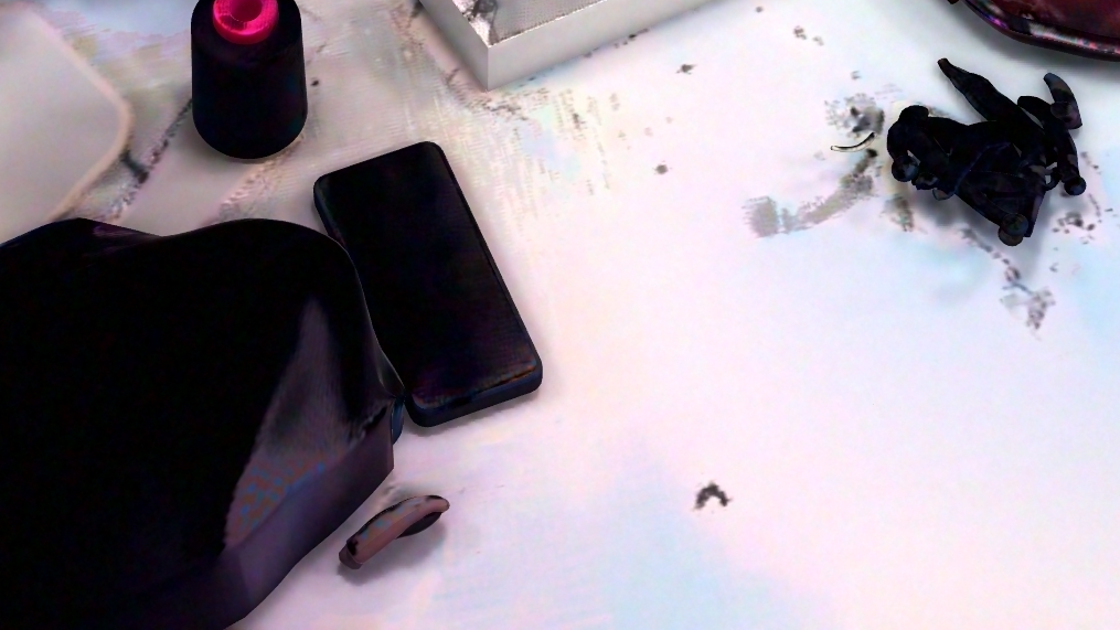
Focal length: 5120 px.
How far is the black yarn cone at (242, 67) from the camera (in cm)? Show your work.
Physical size: about 6.2 cm
Opposite edges: (192, 68), (304, 66)
Size in the image = sqrt((304 - 192)^2 + (68 - 66)^2) = 112 px
Distance from the camera = focal length * physical size / size in the image = 5120 * 6.2 / 112 = 283.4 cm
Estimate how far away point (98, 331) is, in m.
2.722
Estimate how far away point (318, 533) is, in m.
2.713
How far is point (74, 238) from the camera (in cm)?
280.6
